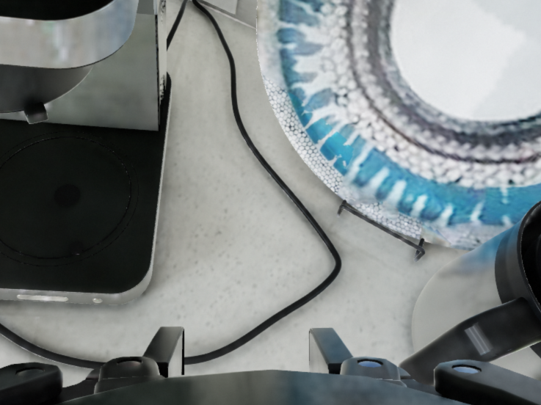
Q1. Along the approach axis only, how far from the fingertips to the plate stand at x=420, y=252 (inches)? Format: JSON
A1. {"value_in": 13.8}

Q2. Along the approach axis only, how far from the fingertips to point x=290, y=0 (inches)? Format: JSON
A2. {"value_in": 13.2}

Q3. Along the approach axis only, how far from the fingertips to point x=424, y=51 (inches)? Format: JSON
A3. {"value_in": 12.3}

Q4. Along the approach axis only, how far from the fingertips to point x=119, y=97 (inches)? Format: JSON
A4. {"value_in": 12.8}

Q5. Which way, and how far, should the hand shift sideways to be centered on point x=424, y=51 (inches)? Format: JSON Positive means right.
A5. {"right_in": 6.6}

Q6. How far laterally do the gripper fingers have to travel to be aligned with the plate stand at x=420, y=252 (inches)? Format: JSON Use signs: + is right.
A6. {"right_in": 6.7}

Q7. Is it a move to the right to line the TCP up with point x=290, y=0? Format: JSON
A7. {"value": true}

